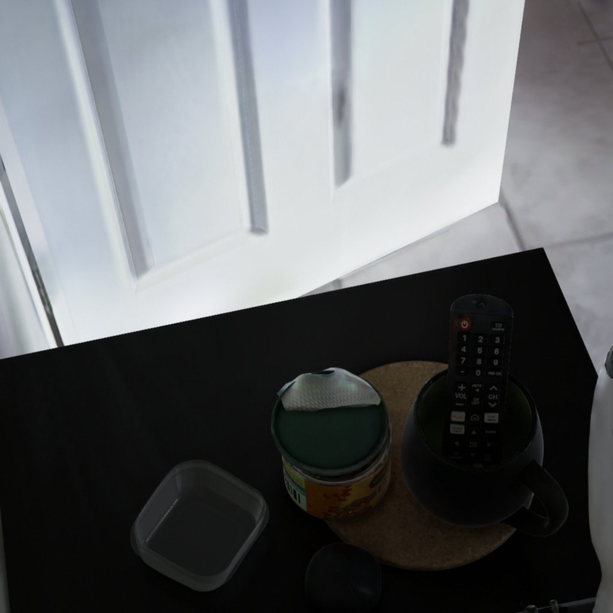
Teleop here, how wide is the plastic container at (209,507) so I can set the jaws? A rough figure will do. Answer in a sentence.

The physical width of the plastic container at (209,507) comes out to 9cm.

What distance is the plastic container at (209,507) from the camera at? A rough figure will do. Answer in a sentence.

The camera is separated from the plastic container at (209,507) by 101cm.

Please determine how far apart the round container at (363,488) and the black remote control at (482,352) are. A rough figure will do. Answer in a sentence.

A straight line from the round container at (363,488) to the black remote control at (482,352) would be 14cm long.

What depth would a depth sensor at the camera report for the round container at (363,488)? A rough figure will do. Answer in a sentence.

The round container at (363,488) appears at a camera distance of 96cm.

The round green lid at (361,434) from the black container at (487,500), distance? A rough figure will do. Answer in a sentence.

The round green lid at (361,434) and the black container at (487,500) are 11cm apart.

